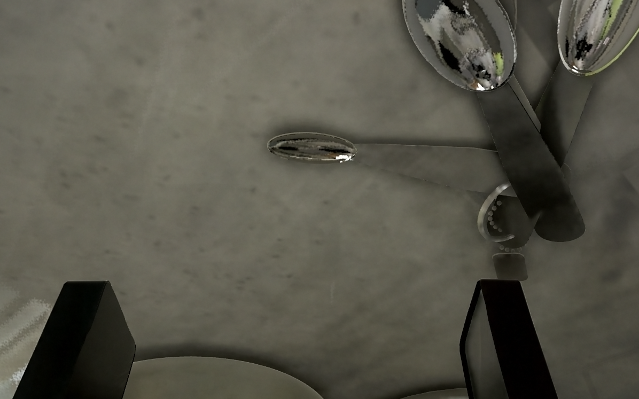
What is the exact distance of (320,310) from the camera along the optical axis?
258 millimetres

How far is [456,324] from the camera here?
272 millimetres

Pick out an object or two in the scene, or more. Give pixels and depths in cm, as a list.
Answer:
- steel measuring spoons (455, 45): 16.1 cm

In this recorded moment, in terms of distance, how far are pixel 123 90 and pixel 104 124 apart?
16mm

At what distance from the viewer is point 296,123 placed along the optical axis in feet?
0.599

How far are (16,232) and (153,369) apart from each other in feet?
0.294

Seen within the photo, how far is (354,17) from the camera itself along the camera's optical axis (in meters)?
0.158

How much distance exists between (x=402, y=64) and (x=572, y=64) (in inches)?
1.99

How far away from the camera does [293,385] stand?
0.278 meters

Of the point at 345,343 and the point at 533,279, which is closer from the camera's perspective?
the point at 533,279

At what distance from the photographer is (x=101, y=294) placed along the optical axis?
0.298 feet

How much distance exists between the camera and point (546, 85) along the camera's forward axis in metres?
0.177

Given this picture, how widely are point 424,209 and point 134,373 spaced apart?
15.5 centimetres

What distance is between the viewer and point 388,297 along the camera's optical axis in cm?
25.4

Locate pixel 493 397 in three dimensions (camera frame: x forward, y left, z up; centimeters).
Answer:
(8.6, -2.7, -3.1)

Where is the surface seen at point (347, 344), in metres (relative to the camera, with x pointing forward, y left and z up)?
(0.280, -0.014, -0.073)

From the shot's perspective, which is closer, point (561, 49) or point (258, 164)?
point (561, 49)

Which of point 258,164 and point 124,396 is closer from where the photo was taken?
point 258,164
